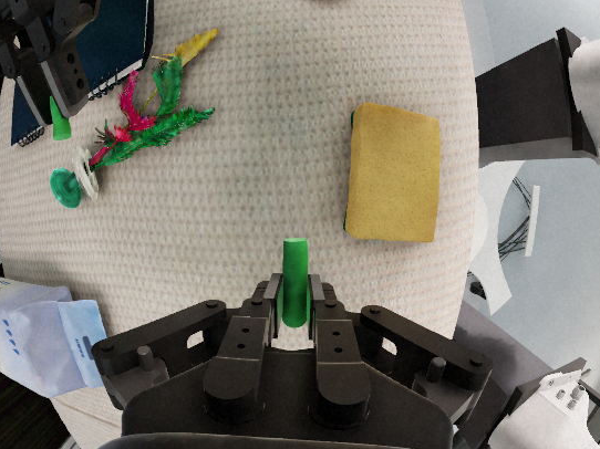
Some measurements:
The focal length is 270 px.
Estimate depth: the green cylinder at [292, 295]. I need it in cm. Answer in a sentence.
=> The camera sees the green cylinder at [292, 295] at a depth of 14cm.
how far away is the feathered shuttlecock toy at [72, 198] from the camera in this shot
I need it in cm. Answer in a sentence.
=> The photo places the feathered shuttlecock toy at [72, 198] at a depth of 18cm.
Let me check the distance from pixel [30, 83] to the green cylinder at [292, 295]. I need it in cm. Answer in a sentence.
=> The direct distance between pixel [30, 83] and the green cylinder at [292, 295] works out to 19cm.
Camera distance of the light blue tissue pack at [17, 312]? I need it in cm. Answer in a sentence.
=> Looking through the camera, the light blue tissue pack at [17, 312] is about 14cm away.
